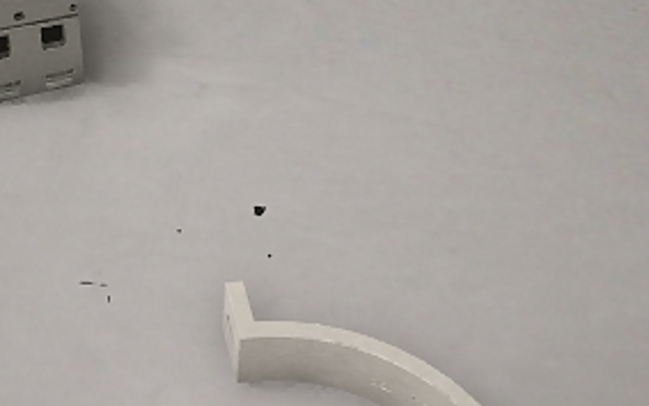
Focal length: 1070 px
(1) Who's farther from the camera here, the surface at x=544, y=30 or the surface at x=79, y=267?
(A) the surface at x=79, y=267 (B) the surface at x=544, y=30
Solution: B
(2) The surface at x=402, y=372 or the surface at x=14, y=106: which one is nearer the camera?
(A) the surface at x=402, y=372 (B) the surface at x=14, y=106
Solution: A
(3) How far into the scene is the surface at x=65, y=402, counting from the camera?
(A) 49.9 centimetres (B) 27.0 centimetres
Solution: B
(4) Depth reading at the surface at x=425, y=294?
(A) 30.7 centimetres (B) 14.1 centimetres (C) 6.4 centimetres (D) 66.9 centimetres
Solution: A
